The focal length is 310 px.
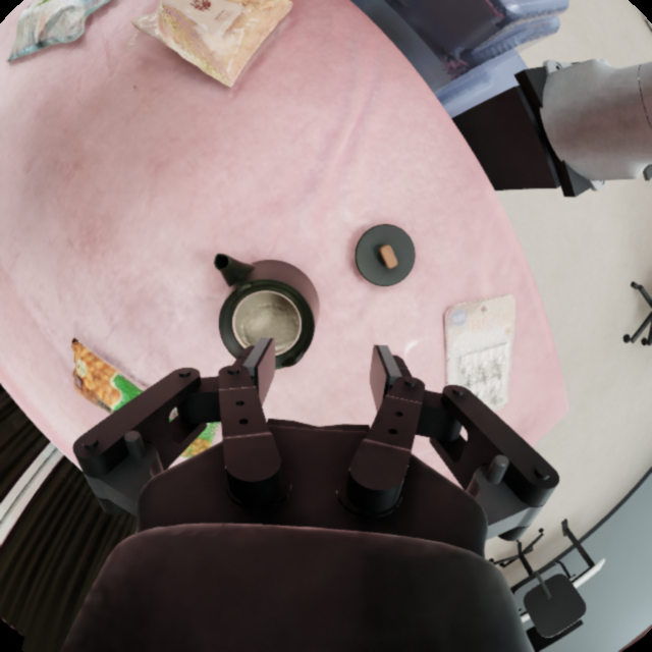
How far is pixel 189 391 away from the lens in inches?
3.98

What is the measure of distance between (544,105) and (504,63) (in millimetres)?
556

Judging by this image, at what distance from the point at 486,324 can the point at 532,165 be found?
230 mm

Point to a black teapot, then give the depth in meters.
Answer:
(249, 312), 0.297 meters

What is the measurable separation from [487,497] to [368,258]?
24.2cm

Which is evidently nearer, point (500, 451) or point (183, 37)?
point (500, 451)

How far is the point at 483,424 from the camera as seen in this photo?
8.6 centimetres

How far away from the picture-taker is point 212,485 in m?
0.06

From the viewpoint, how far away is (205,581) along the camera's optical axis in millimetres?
20

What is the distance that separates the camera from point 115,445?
0.215 feet

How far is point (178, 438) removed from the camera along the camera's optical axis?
9.9 centimetres

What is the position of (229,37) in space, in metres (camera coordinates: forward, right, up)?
(0.177, -0.086, 0.258)

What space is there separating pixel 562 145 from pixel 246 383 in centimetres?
40.7

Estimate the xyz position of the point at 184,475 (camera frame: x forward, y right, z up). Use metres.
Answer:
(0.062, -0.034, -0.036)

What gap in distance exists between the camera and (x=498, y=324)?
13.18 inches

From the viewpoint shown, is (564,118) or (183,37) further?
(564,118)

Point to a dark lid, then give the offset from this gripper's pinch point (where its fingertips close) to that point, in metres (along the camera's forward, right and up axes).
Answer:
(374,250), offset (0.125, 0.047, 0.089)

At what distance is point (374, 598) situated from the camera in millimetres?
20

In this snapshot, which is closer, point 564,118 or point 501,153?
point 564,118
